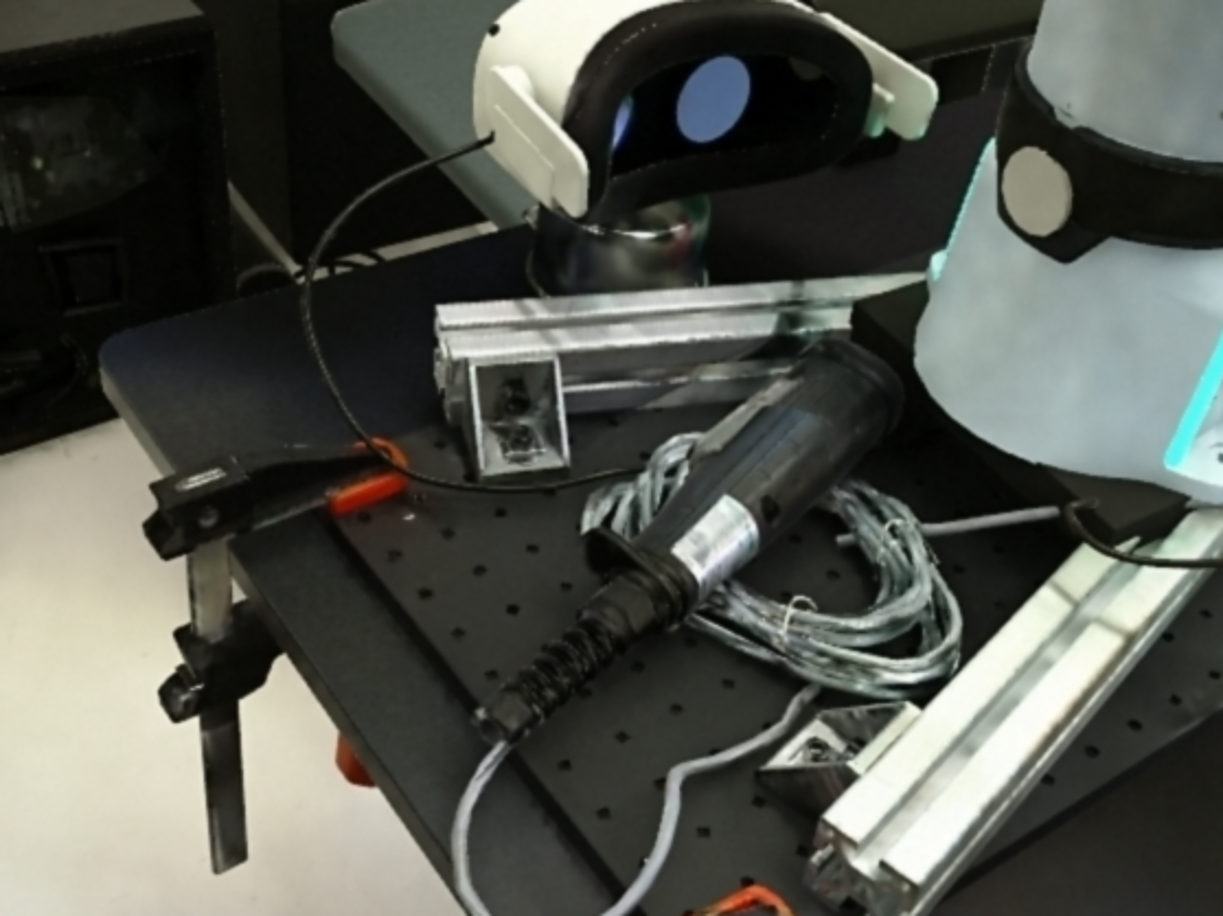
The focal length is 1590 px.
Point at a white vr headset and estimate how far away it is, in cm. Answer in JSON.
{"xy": [649, 66], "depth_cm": 69.8}
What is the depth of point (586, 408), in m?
0.72
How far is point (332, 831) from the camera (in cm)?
139.2
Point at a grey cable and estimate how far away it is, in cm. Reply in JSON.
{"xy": [803, 643], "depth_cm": 60.5}
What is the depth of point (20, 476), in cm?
166.8
